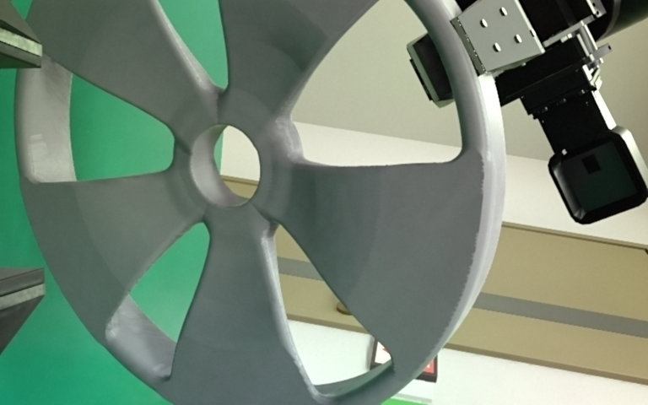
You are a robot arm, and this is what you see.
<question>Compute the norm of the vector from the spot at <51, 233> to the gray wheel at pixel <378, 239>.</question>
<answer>0.218 m</answer>
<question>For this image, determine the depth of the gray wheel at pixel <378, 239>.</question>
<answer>0.337 m</answer>
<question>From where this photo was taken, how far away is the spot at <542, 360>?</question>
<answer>1.961 m</answer>
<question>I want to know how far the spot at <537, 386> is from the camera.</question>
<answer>1.872 m</answer>
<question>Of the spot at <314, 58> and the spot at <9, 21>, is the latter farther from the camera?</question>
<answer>Nope</answer>
